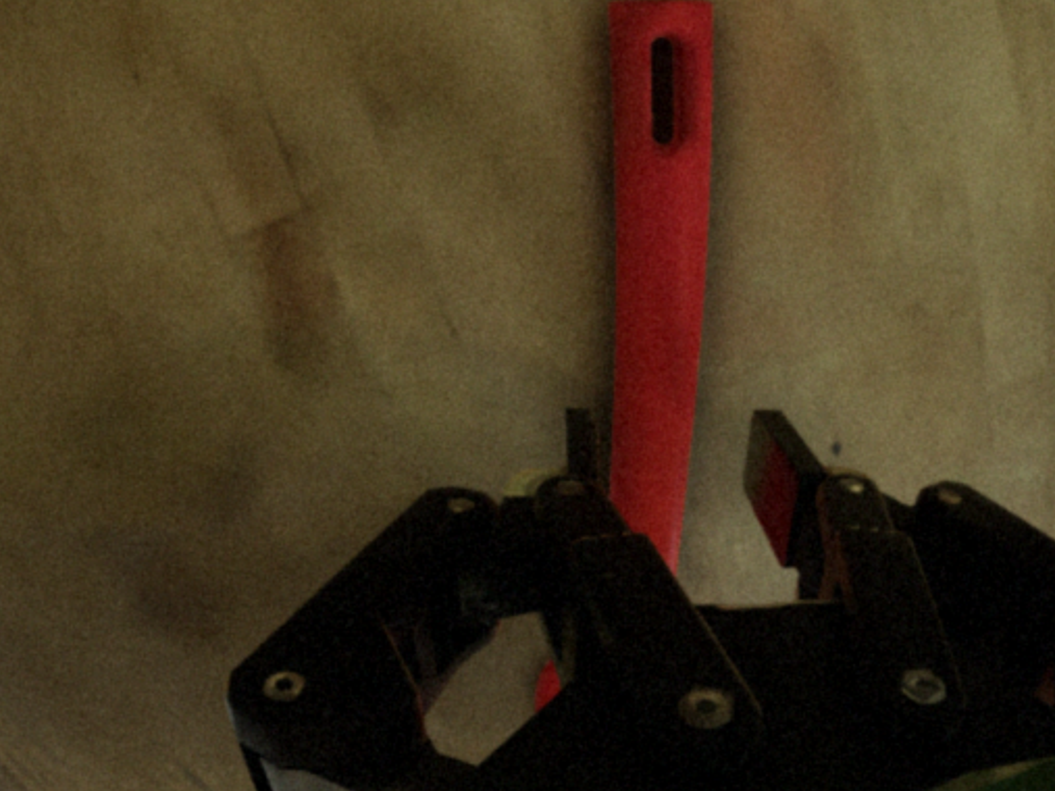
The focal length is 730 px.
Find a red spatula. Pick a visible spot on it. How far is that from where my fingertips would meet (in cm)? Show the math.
Where the fingertips would meet: pixel (671, 442), depth ≈ 17.0 cm
Red spatula: pixel (650, 275), depth ≈ 16.4 cm
Forward = object depth - fingertip depth = 16.4 - 17.0 = -0.6 cm
Right of the fingertips ≈ -0.6 cm
Down from the fingertips ≈ -3.8 cm
Straight-line distance = sqrt(forward^2 + right^2 + down^2) = sqrt((-0.6)^2 + (-0.6)^2 + (-3.8)^2) = 3.9 cm
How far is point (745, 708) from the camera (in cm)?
7.0
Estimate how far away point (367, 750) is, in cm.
7.5
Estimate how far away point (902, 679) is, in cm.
7.2
